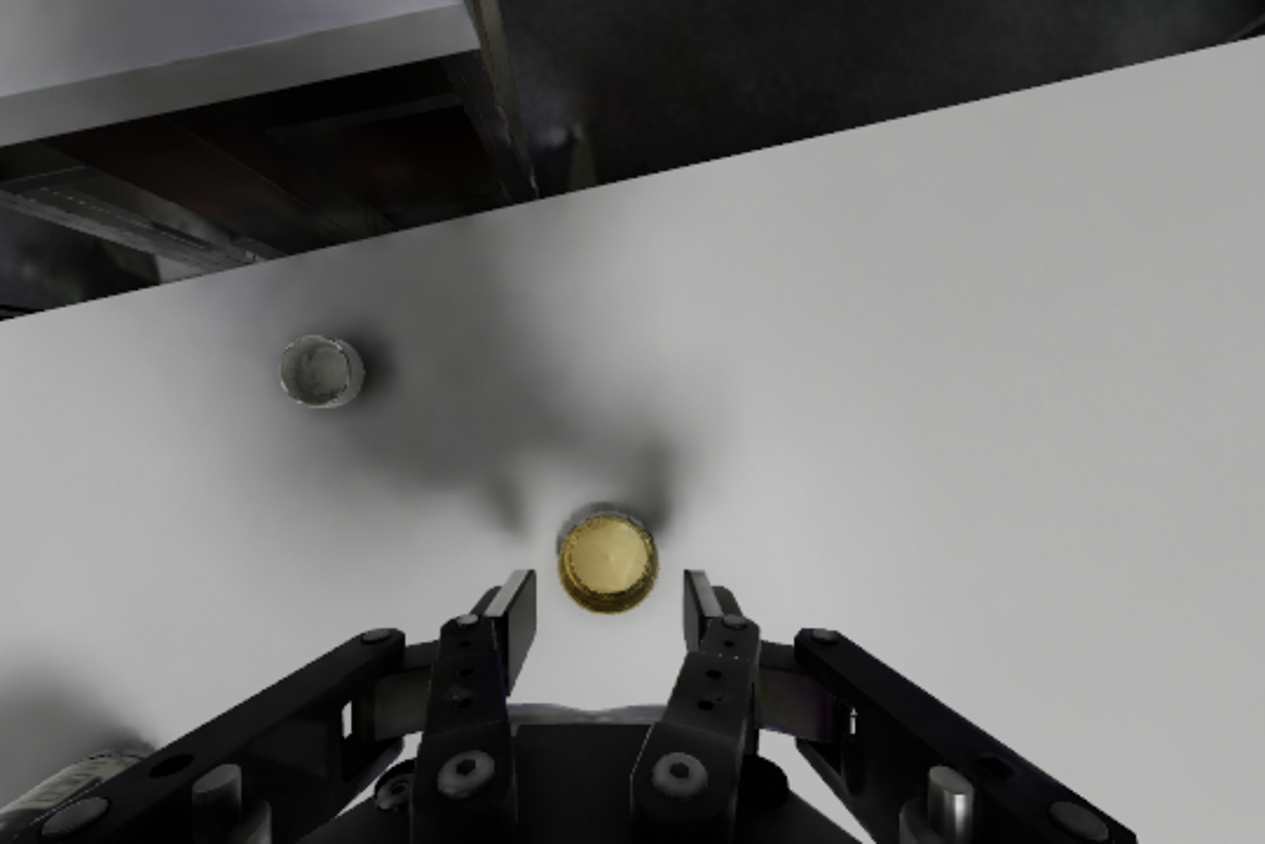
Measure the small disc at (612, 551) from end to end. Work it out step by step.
Real size ≈ 4.2 cm
Endpoints: (592, 611), (625, 513)
Size in the image = √((625 - 592)² + (611 - 513)²) = 103 px
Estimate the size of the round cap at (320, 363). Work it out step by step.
Real size ≈ 2.9 cm
Endpoints: (320, 335), (320, 407)
Size in the image = 407 - 335 = 72 px
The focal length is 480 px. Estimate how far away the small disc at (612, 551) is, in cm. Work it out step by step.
Distance = focal length × real size / size in the image = 480 × 4.2 / 103 = 19.6 cm
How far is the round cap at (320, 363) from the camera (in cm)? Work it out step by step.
Distance = focal length × real size / size in the image = 480 × 2.9 / 72 = 19.3 cm
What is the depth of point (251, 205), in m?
0.468
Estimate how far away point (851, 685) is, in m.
0.088
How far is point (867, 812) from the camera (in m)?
0.084
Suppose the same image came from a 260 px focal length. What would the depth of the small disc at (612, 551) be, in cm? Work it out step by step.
Distance = focal length × real size / size in the image = 260 × 4.2 / 103 = 10.6 cm
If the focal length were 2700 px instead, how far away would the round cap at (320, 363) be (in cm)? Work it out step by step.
Distance = focal length × real size / size in the image = 2700 × 2.9 / 72 = 108.8 cm
